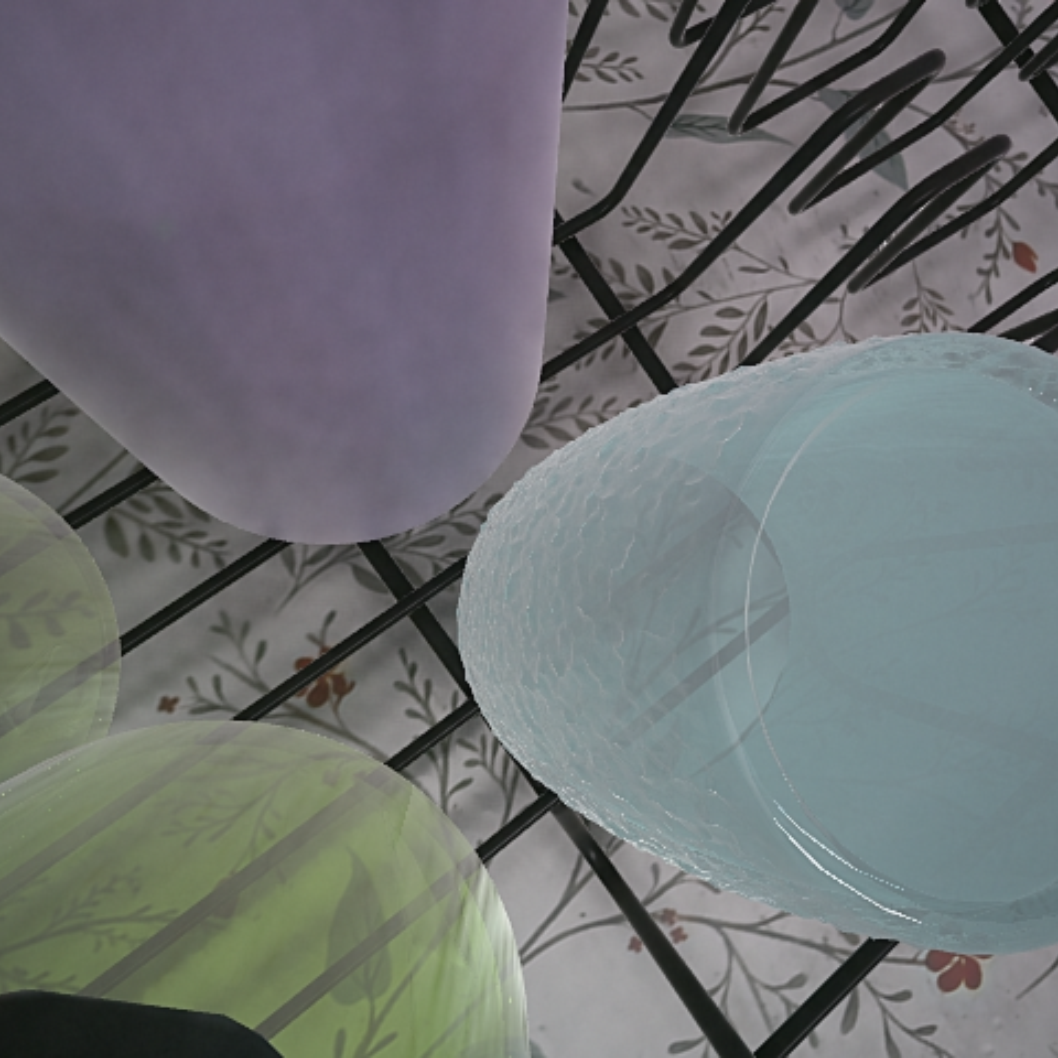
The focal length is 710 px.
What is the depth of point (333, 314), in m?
0.064
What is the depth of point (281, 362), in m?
0.068
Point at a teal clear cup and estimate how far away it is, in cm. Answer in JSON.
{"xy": [757, 679], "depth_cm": 5.6}
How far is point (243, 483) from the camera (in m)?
0.103
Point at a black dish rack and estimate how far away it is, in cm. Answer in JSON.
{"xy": [937, 190], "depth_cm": 11.4}
